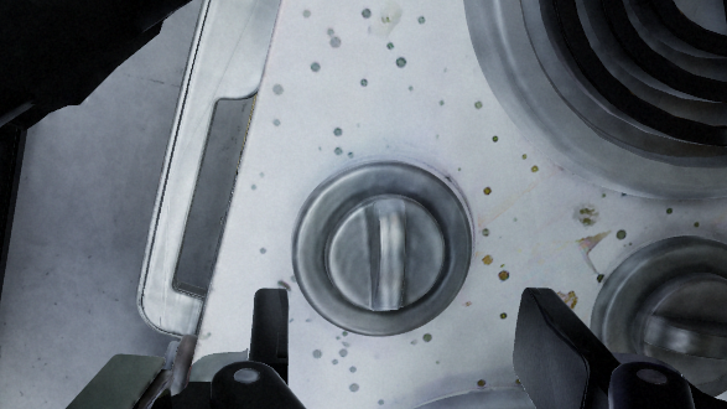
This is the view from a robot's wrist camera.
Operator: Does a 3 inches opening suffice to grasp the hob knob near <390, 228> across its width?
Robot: yes
